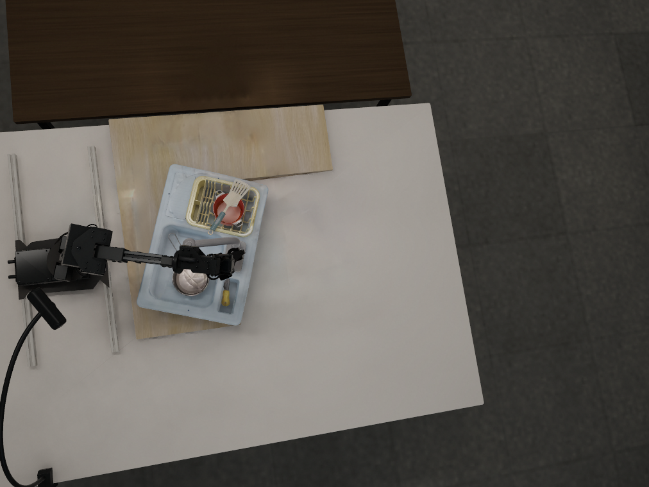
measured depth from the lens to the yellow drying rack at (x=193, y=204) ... 1.51m
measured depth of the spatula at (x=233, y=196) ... 1.53m
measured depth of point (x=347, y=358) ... 1.61m
